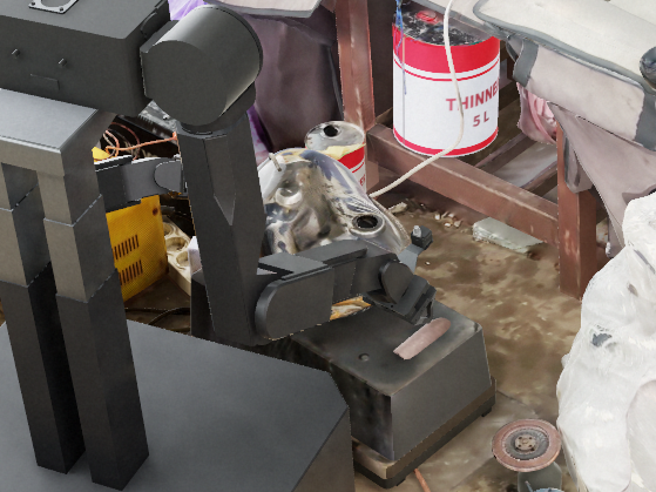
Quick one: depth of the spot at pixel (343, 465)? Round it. Close to 9 feet.
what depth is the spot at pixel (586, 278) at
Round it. 11 feet or so.
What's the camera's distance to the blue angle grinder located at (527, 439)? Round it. Looks like 10 feet.
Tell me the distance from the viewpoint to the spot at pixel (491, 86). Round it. 11 feet or so.
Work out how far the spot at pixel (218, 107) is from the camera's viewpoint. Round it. It's roughly 8 feet from the lens.
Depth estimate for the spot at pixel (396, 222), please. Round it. It's 11 feet away.
